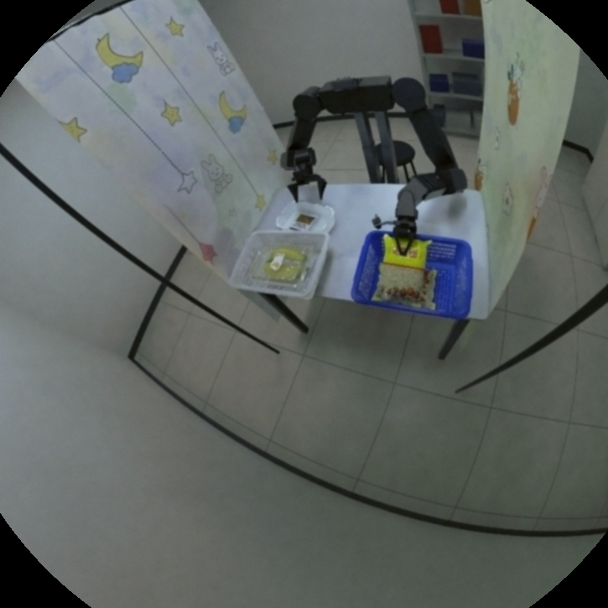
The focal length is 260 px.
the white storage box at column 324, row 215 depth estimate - 105 cm
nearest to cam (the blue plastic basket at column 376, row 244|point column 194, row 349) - the blue plastic basket at column 376, row 244
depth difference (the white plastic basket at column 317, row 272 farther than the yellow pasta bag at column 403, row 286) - 11 cm
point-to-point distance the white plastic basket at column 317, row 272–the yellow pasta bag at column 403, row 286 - 28 cm
